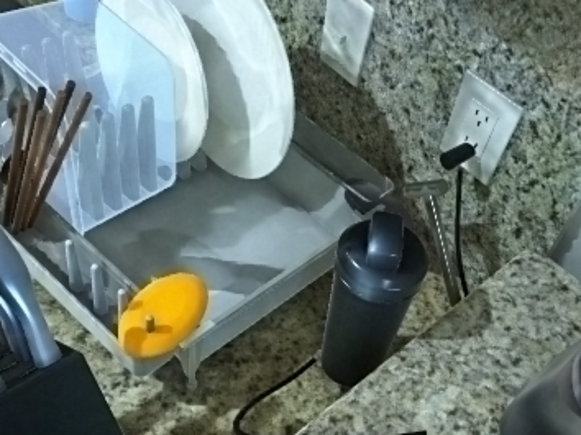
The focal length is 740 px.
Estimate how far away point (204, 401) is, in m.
0.781
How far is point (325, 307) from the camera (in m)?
0.893
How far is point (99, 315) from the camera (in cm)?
75.5
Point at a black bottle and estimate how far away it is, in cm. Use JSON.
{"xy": [393, 274], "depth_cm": 67.6}
